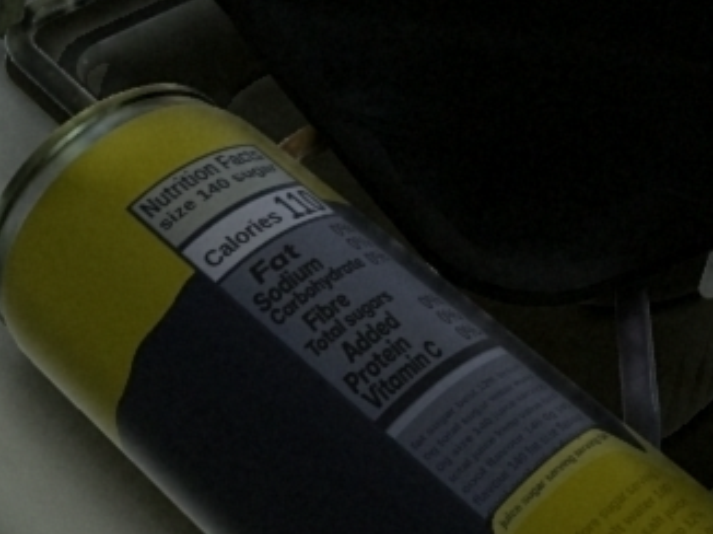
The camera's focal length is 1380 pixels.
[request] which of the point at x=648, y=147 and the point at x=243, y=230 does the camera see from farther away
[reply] the point at x=648, y=147
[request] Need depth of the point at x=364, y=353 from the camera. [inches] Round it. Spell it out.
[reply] eight inches
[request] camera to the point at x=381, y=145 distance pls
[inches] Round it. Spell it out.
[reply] eleven inches
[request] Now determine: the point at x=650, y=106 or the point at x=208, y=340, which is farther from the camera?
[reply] the point at x=650, y=106
